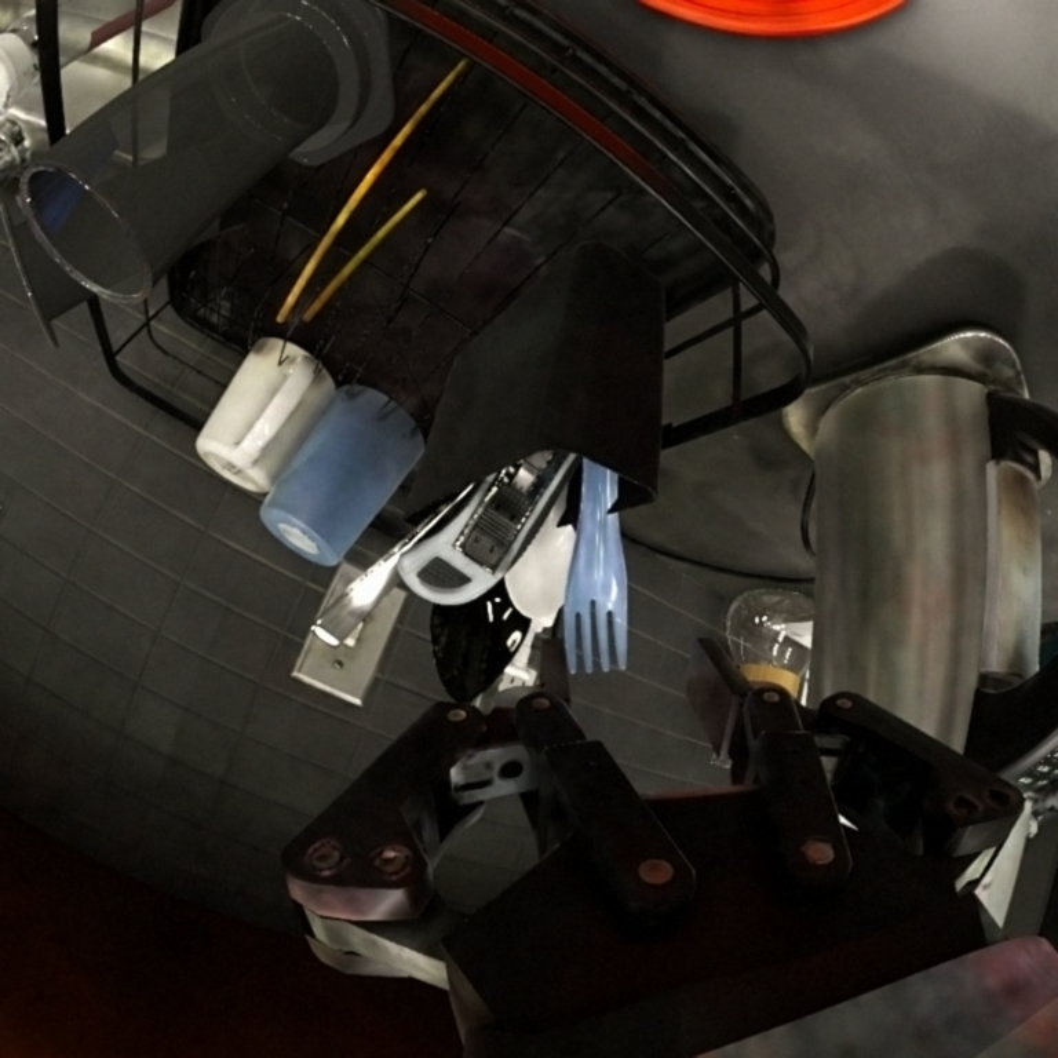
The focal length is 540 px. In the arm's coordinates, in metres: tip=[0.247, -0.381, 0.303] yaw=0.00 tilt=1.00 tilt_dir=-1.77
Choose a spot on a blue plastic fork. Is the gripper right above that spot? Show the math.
Blue plastic fork: at (608, 573)
Going straight down, the gripper lands at: (720, 249)
Error right in the picture ≈ -0.011 m
Error up in the picture ≈ -0.051 m
Picture right, in the arm's axes = (cos(yaw), sin(yaw)) = (cos(0.00), sin(0.00)) = (1.000, 0.000)
Picture up, in the arm's axes = (-sin(yaw), cos(yaw)) = (0.000, 1.000)
Move = error right · picture right + error up · picture up = -0.011 · (1.000, 0.000) + (-0.051) · (0.000, 1.000) = (-0.011, -0.051) m
Goal = tip + move = (0.247, -0.381) + (-0.011, -0.051) = (0.236, -0.432) m
Distance to move = √((-0.011)² + (-0.051)²) = 0.052 m
Lined up (within 0.02 m)? 0.052 ≥ 0.02, so no
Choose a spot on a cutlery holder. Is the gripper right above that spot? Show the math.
Cutlery holder: at (558, 371)
Going straight down, the gripper lands at: (720, 249)
Error right in the picture ≈ -0.051 m
Error up in the picture ≈ 0.018 m (measured parallel to the ground, though from here the point appears below the landing spot)
Picture right, in the arm's axes = (cos(yaw), sin(yaw)) = (cos(0.00), sin(0.00)) = (1.000, 0.000)
Picture up, in the arm's axes = (-sin(yaw), cos(yaw)) = (0.000, 1.000)
Move = error right · picture right + error up · picture up = -0.051 · (1.000, 0.000) + 0.018 · (0.000, 1.000) = (-0.051, 0.018) m
Goal = tip + move = (0.247, -0.381) + (-0.051, 0.018) = (0.196, -0.363) m
Distance to move = √((-0.051)² + 0.018²) = 0.054 m
Lined up (within 0.02 m)? 0.054 ≥ 0.02, so no
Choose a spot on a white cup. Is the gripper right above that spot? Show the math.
White cup: at (270, 408)
Going straight down, the gripper lands at: (720, 249)
Error right in the picture ≈ -0.242 m
Error up in the picture ≈ -0.098 m
Picture right, in the arm's axes = (cos(yaw), sin(yaw)) = (cos(0.00), sin(0.00)) = (1.000, 0.000)
Picture up, in the arm's axes = (-sin(yaw), cos(yaw)) = (0.000, 1.000)
Move = error right · picture right + error up · picture up = -0.242 · (1.000, 0.000) + (-0.098) · (0.000, 1.000) = (-0.242, -0.098) m
Goal = tip + move = (0.247, -0.381) + (-0.242, -0.098) = (0.005, -0.479) m
Distance to move = √((-0.242)² + (-0.098)²) = 0.261 m
Lined up (within 0.02 m)? 0.261 ≥ 0.02, so no
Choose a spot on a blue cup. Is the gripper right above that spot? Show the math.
Blue cup: at (361, 460)
Going straight down, the gripper lands at: (720, 249)
Error right in the picture ≈ -0.192 m
Error up in the picture ≈ -0.157 m
Picture right, in the arm's axes = (cos(yaw), sin(yaw)) = (cos(0.00), sin(0.00)) = (1.000, 0.000)
Picture up, in the arm's axes = (-sin(yaw), cos(yaw)) = (0.000, 1.000)
Move = error right · picture right + error up · picture up = -0.192 · (1.000, 0.000) + (-0.157) · (0.000, 1.000) = (-0.192, -0.157) m
Goal = tip + move = (0.247, -0.381) + (-0.192, -0.157) = (0.055, -0.538) m
Distance to move = √((-0.192)² + (-0.157)²) = 0.248 m
Lined up (within 0.02 m)? 0.248 ≥ 0.02, so no
